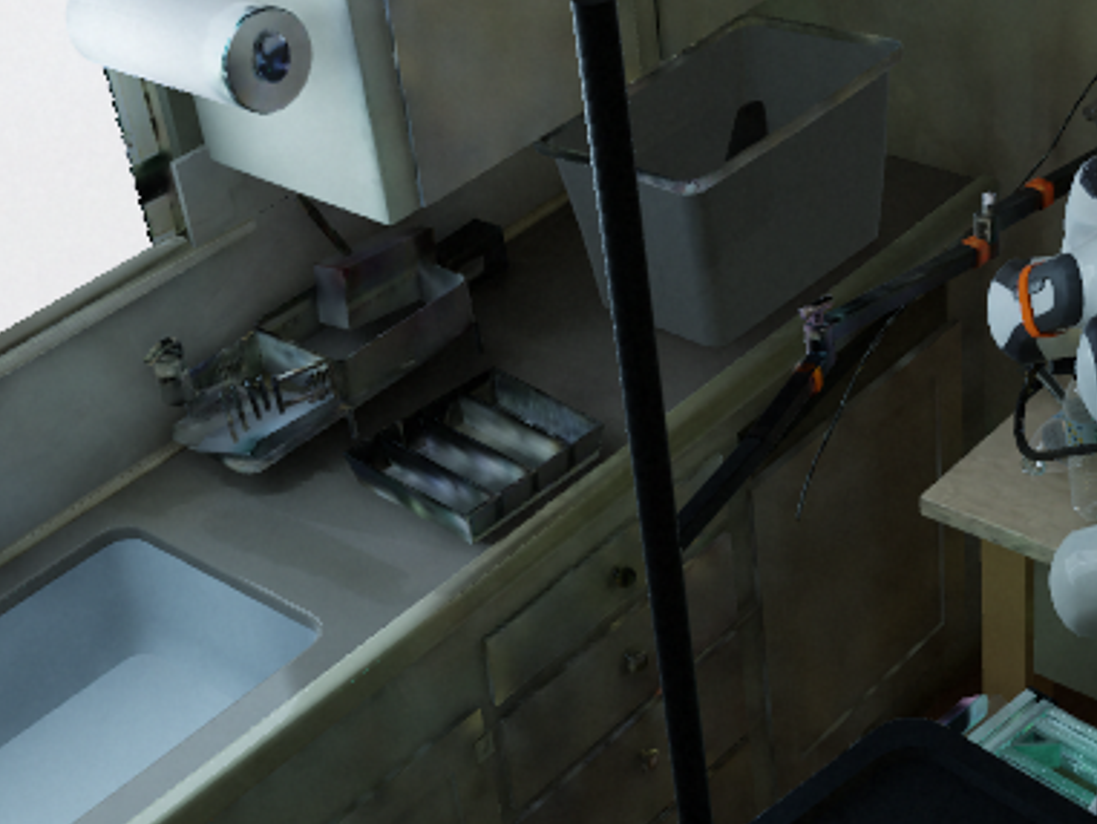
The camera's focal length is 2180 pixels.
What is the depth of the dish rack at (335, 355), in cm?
289.4
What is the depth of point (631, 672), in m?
2.79
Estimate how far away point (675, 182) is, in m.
2.60
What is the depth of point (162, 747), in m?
2.55
